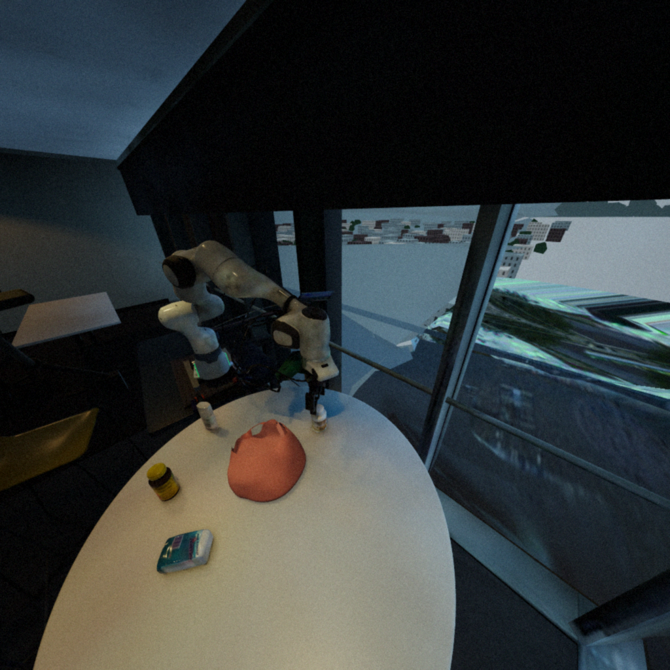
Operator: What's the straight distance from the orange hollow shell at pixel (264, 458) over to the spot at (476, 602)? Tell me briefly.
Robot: About 148.8 centimeters, straight-line.
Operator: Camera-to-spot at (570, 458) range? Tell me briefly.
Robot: About 84.5 centimeters from the camera.
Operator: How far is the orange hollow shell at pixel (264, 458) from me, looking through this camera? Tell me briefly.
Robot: I'd estimate 56.4 centimeters.
